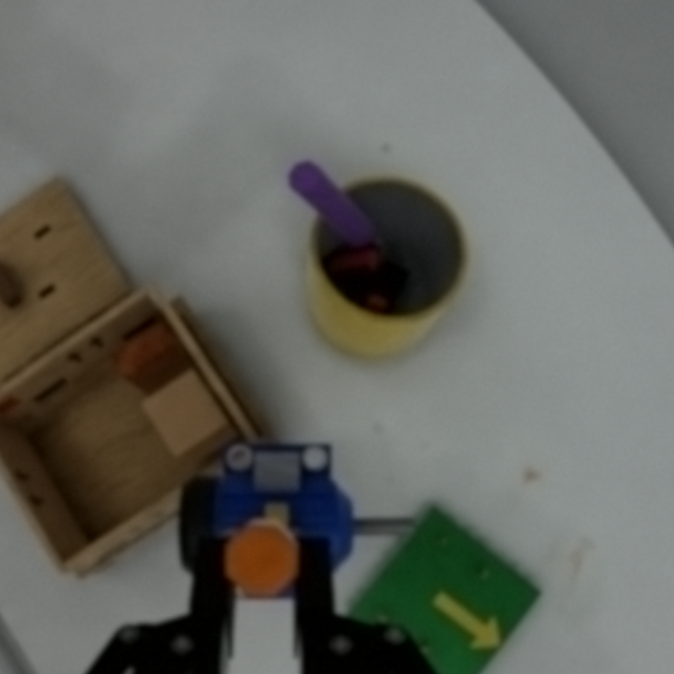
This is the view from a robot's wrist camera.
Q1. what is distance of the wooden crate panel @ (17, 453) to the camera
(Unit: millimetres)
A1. Close to 293 mm.

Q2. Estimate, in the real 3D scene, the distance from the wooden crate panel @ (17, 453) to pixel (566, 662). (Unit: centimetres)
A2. About 33.1 cm, straight-line.

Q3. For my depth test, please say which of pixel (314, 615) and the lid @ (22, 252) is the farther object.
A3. The lid @ (22, 252), I'd say.

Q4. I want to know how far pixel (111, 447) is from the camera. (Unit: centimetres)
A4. I'd say 33.4 cm.

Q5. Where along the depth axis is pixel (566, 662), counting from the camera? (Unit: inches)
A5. It's 13.4 in away.

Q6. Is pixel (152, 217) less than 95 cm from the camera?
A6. Yes

